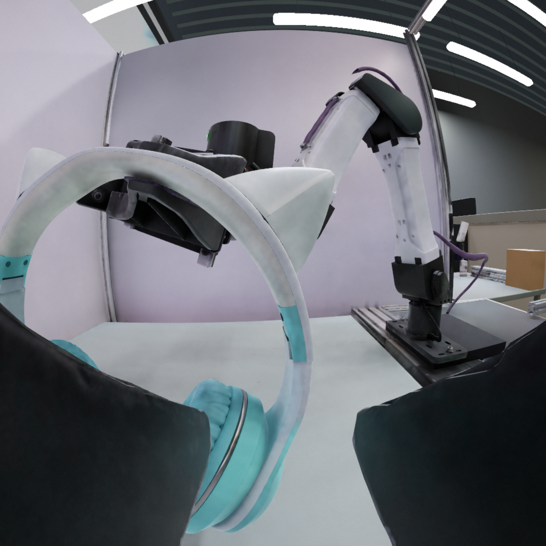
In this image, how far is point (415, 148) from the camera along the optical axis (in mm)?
338

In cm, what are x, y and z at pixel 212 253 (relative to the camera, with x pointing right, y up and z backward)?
(-4.2, 1.4, -18.0)

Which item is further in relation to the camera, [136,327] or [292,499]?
[136,327]

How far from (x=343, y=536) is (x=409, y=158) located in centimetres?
44.6

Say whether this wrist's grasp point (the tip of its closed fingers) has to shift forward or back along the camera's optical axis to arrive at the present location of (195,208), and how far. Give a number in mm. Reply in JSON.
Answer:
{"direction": "forward", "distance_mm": 58}

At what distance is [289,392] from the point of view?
10.2 cm

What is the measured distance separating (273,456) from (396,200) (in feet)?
1.262

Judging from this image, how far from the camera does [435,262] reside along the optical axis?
0.372 meters

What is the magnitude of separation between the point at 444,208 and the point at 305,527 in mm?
827

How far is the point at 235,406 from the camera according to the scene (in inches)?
4.04

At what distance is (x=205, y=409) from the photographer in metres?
0.093

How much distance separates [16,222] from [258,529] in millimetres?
241

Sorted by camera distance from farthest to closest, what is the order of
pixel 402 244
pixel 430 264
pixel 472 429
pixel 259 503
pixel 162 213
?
pixel 402 244 > pixel 430 264 > pixel 162 213 > pixel 259 503 > pixel 472 429

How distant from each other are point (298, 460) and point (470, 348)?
1.090ft

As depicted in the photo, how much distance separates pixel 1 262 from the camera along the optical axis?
0.277 feet

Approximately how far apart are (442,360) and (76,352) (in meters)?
0.427

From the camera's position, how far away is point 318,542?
0.116 metres

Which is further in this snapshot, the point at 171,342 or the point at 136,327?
the point at 136,327

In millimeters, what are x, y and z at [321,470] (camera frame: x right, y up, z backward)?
(43, -176, -191)

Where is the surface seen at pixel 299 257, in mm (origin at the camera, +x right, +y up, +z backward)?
(11, 6, -106)

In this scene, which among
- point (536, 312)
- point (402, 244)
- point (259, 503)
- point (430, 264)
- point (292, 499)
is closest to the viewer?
point (259, 503)

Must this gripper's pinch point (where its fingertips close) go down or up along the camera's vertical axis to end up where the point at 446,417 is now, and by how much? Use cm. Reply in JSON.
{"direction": "up", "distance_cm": 1.7}

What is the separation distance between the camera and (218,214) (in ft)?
0.301

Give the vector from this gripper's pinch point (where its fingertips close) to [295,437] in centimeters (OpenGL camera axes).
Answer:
(2.1, -13.3, -17.5)

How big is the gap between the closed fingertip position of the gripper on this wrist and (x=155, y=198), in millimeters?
88

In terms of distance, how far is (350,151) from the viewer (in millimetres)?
302

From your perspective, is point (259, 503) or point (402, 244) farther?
point (402, 244)
